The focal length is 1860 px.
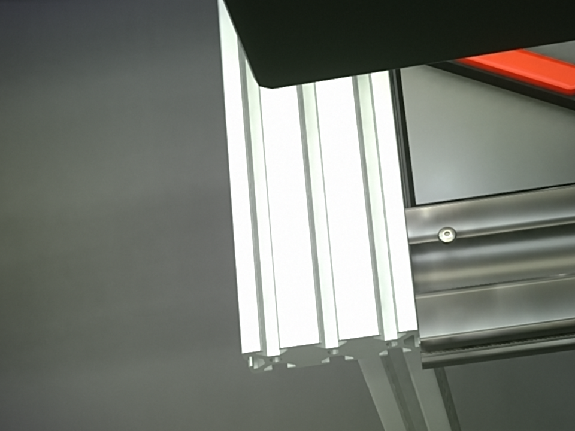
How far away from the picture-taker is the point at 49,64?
194.7cm

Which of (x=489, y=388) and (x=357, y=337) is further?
(x=489, y=388)

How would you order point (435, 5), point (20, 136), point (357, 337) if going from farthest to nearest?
1. point (20, 136)
2. point (357, 337)
3. point (435, 5)

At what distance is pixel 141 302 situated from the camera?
1.812 m

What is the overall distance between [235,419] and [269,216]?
2.637ft

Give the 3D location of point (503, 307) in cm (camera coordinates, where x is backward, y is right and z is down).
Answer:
(-92.0, 10.7, 4.5)

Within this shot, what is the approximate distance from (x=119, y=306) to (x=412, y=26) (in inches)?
52.19

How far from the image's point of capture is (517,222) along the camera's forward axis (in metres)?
0.938

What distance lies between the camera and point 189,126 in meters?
1.886

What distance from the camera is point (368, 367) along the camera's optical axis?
3.356ft

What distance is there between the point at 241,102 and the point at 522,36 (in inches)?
19.01

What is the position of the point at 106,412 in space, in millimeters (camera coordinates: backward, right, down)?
(-1770, -172, 187)

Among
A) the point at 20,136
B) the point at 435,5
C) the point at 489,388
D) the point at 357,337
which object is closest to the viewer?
the point at 435,5

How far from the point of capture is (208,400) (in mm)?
1757

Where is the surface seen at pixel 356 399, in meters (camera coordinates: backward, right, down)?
(-1.731, 0.064, 0.171)

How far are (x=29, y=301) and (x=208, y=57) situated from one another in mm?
314

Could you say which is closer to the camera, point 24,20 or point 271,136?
point 271,136

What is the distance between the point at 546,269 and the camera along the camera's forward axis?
0.938m

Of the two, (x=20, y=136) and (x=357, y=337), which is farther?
(x=20, y=136)

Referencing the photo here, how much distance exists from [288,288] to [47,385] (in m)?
0.889

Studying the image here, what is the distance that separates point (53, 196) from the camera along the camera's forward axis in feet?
6.168

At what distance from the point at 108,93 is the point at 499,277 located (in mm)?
1034

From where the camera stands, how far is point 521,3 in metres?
0.506
